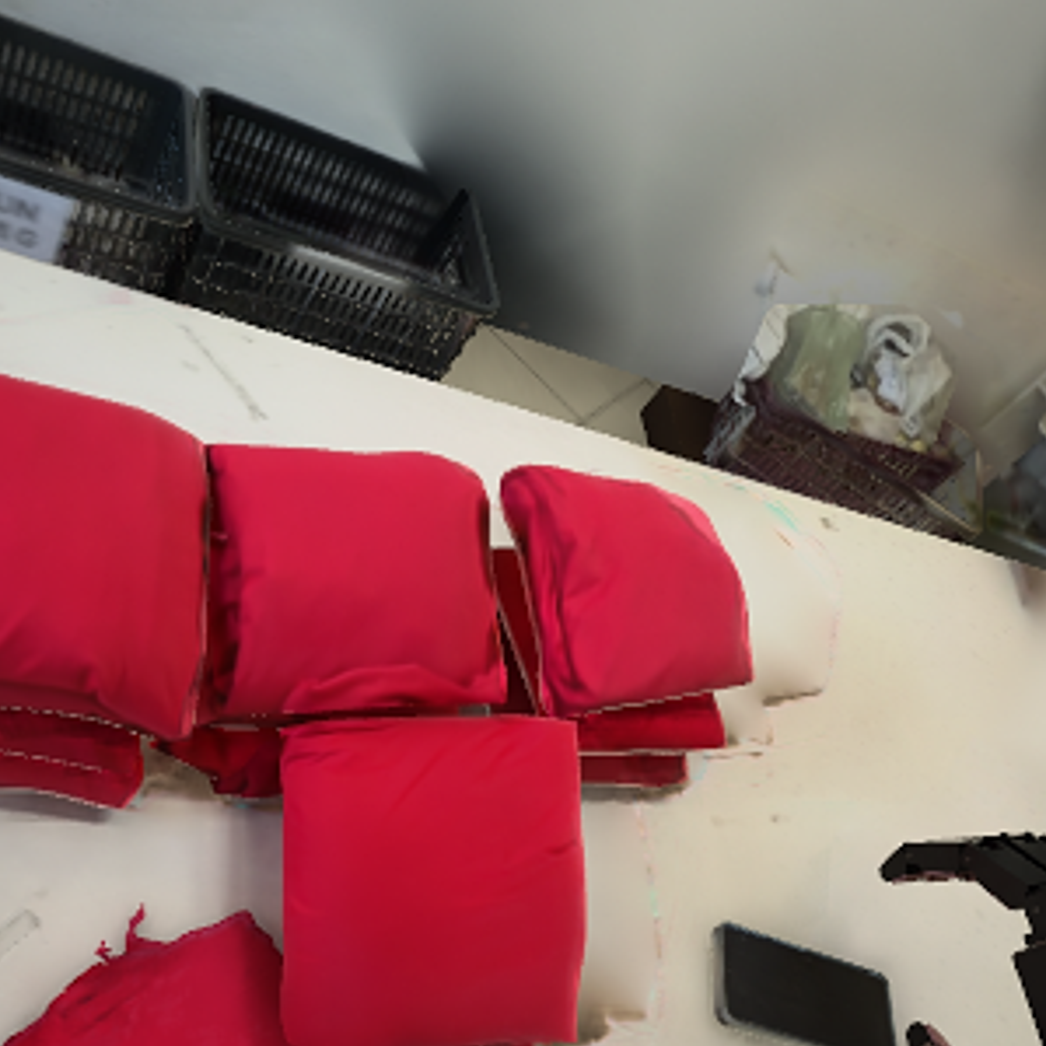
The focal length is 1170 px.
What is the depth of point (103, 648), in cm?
64.3
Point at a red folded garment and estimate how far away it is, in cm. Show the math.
Pixel: (421, 809)
Opposite edges: (284, 888), (587, 888)
Span in pixels = 587 - 284 = 303 px
Actual span ~ 18.2 cm
Distance = focal length * actual span / span in pixels = 1170 * 18.2 / 303 = 70.3 cm
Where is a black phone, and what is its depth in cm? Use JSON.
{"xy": [834, 1005], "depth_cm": 92.8}
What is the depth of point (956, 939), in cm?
106.9
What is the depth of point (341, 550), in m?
0.74
